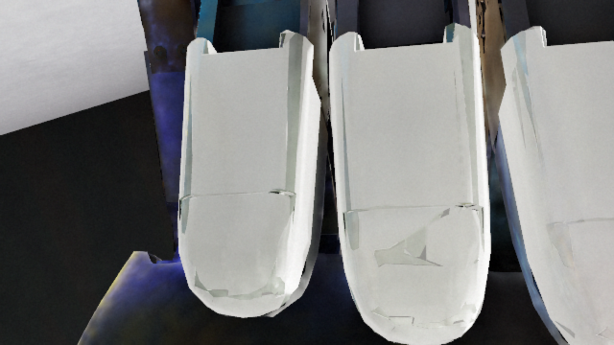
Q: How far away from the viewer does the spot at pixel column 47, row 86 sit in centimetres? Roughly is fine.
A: Approximately 44 cm.
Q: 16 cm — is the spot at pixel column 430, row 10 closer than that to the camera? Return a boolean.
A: True
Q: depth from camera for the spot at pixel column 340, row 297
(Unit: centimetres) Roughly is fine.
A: Approximately 8 cm.
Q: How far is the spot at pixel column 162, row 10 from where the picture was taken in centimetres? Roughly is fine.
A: Approximately 10 cm.
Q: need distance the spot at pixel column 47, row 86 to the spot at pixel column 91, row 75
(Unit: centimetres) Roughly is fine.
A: Approximately 4 cm.
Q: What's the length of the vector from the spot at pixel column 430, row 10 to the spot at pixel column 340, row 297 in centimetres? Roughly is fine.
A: Approximately 5 cm.
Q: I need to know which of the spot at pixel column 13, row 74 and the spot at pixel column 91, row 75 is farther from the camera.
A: The spot at pixel column 91, row 75.
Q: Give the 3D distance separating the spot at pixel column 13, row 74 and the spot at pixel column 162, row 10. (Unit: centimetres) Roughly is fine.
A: Approximately 32 cm.
